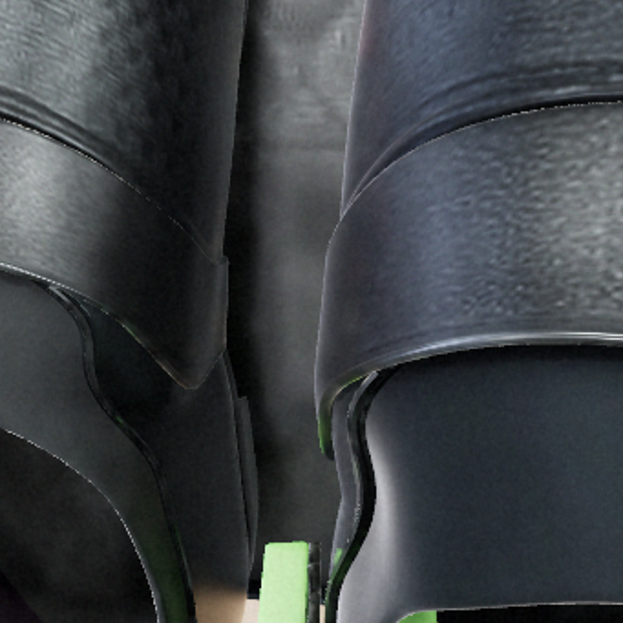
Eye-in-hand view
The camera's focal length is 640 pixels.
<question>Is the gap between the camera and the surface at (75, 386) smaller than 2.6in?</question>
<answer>No.</answer>
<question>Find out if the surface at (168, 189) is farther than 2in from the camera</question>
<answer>Yes.</answer>
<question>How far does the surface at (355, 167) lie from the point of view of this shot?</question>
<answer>Approx. 3in.</answer>
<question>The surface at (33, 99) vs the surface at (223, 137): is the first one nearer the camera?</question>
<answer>Yes.</answer>
